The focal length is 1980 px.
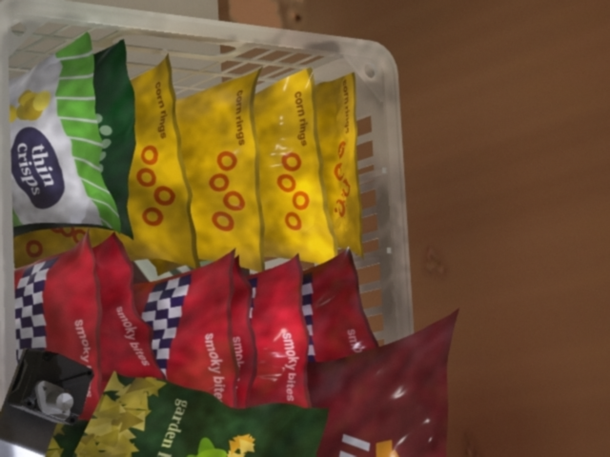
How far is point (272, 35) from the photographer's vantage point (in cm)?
131.8

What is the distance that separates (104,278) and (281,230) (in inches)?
6.73

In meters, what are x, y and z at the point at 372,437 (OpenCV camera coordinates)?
(0.044, 0.137, 1.290)

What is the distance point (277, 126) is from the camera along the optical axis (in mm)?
1377

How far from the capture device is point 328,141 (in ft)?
4.622

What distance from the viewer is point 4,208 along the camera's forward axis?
1185 mm

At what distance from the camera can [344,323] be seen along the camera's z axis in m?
1.339

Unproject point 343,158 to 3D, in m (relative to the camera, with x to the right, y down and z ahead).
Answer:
(0.027, -0.050, 1.400)

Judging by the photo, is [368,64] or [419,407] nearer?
[419,407]

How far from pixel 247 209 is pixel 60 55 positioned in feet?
0.560

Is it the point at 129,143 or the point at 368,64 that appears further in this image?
the point at 368,64

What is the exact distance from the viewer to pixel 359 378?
4.266ft

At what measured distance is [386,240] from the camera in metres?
1.359

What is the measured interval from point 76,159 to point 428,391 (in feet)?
0.896

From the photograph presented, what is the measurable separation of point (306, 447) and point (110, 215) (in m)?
0.193

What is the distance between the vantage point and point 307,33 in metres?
1.333

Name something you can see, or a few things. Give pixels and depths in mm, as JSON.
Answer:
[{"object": "white snack crate", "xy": [363, 61], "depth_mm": 1362}]
